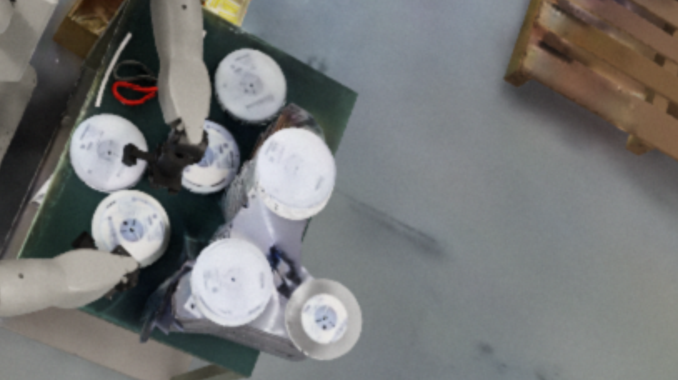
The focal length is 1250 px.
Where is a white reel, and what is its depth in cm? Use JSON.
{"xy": [259, 105], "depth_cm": 292.7}
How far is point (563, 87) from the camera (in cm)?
402.4
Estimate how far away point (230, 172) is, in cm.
287.5
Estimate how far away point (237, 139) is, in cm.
292.1
